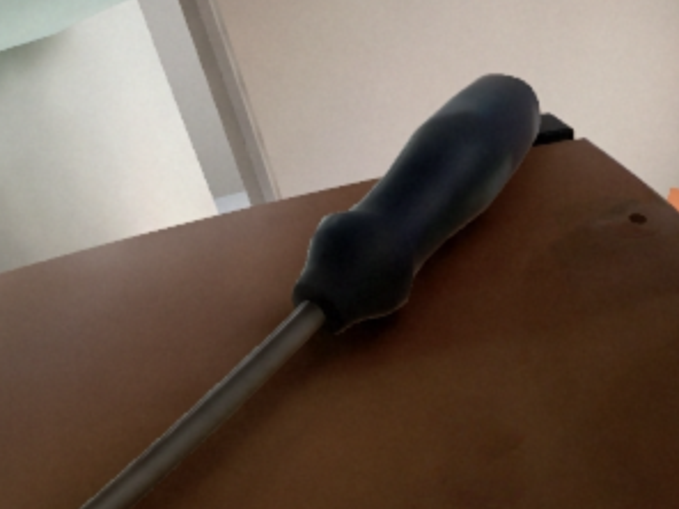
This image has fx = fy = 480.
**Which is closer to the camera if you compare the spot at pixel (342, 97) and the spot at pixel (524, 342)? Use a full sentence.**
The spot at pixel (342, 97) and the spot at pixel (524, 342) differ in depth, and the closer of them is the spot at pixel (524, 342).

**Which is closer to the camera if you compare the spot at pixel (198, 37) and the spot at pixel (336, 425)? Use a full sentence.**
The spot at pixel (198, 37) and the spot at pixel (336, 425) differ in depth, and the closer of them is the spot at pixel (336, 425).

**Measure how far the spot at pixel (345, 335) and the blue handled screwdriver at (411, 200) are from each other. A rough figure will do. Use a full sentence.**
A string stretched from the spot at pixel (345, 335) to the blue handled screwdriver at (411, 200) would measure 3 centimeters.

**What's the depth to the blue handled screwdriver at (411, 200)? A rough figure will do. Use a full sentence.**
In this image, the depth of the blue handled screwdriver at (411, 200) is roughly 9 centimeters.

